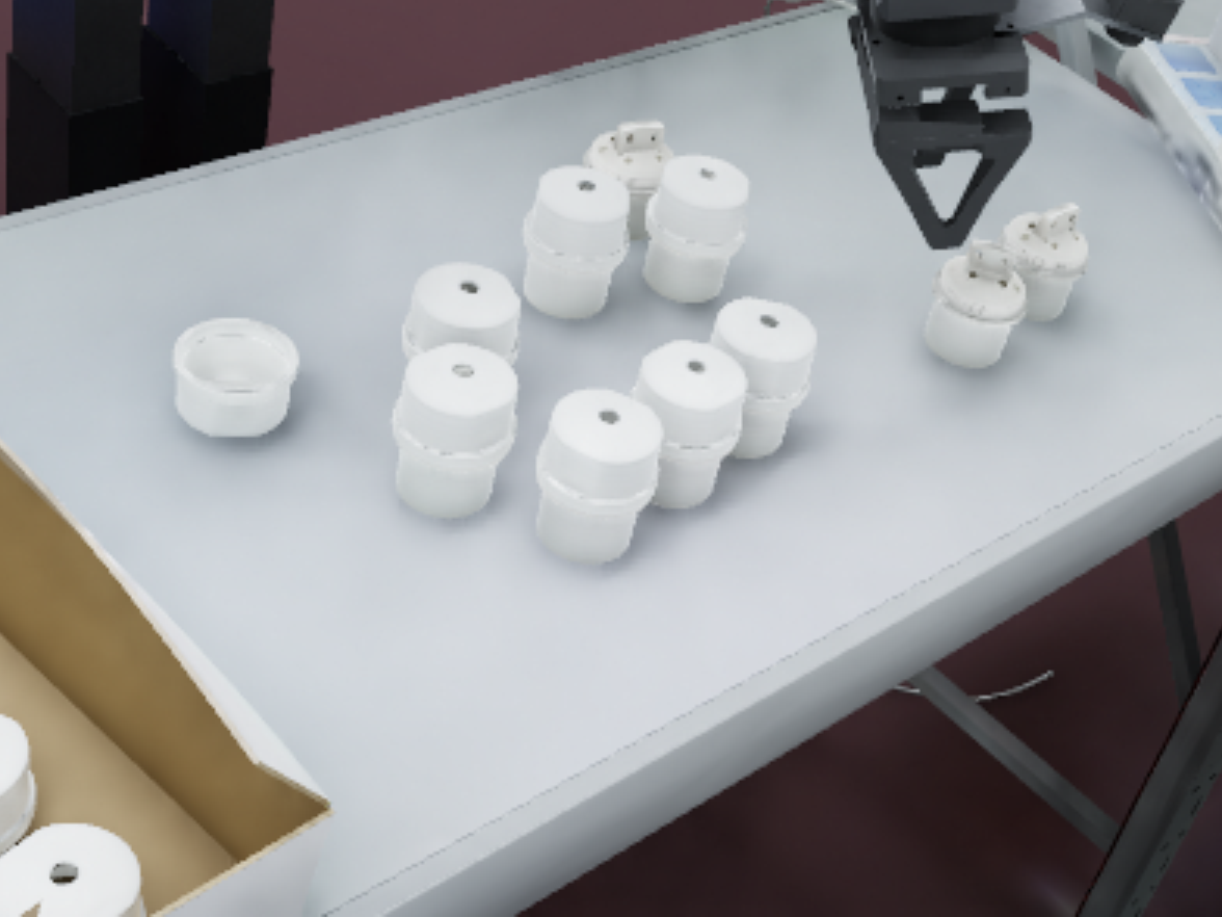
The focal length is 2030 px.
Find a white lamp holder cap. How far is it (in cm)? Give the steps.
Position in the image: (475, 413)
Endpoints: (455, 343), (455, 467)
Span in the image = 467 - 343 = 124 px
Actual span ≈ 5.2 cm
Depth = focal length · actual span / span in the image = 2030 · 5.2 / 124 = 85.1 cm
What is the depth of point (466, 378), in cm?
82.1
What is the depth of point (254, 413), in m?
0.845
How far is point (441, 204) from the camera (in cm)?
102.6
